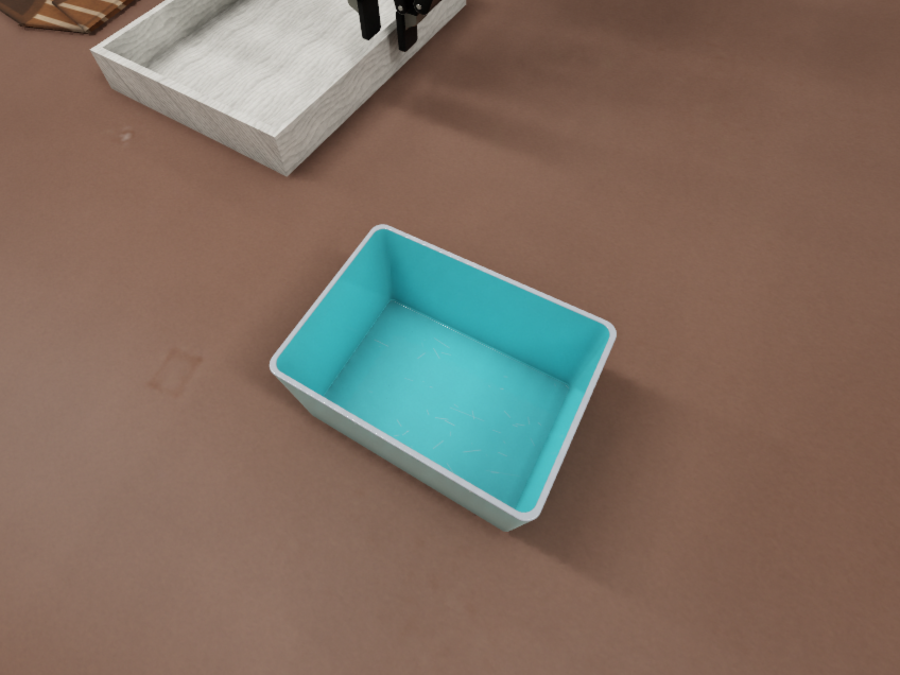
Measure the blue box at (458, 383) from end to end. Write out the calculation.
Real span ≈ 14.8 cm
Endpoints: (304, 316), (573, 434)
Apparent span = √((573 - 304)² + (434 - 316)²) = 294 px
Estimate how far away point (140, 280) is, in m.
0.415
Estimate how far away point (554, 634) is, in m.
0.275
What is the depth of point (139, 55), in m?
0.551
